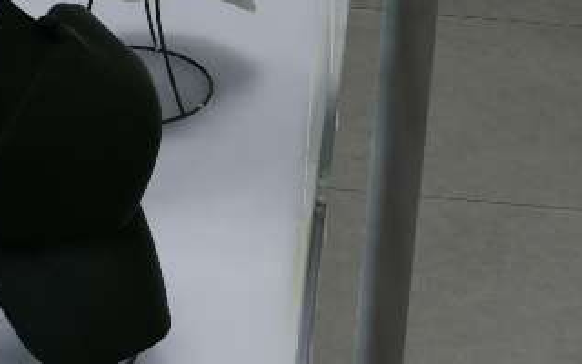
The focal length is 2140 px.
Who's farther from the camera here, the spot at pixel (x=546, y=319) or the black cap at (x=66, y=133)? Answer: The spot at pixel (x=546, y=319).
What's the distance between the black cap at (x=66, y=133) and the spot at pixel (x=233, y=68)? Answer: 52 centimeters.
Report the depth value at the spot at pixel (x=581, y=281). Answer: 293 centimeters.
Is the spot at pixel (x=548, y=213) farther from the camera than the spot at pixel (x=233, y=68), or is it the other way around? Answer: The spot at pixel (x=548, y=213).
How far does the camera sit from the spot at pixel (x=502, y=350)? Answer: 278 centimeters.
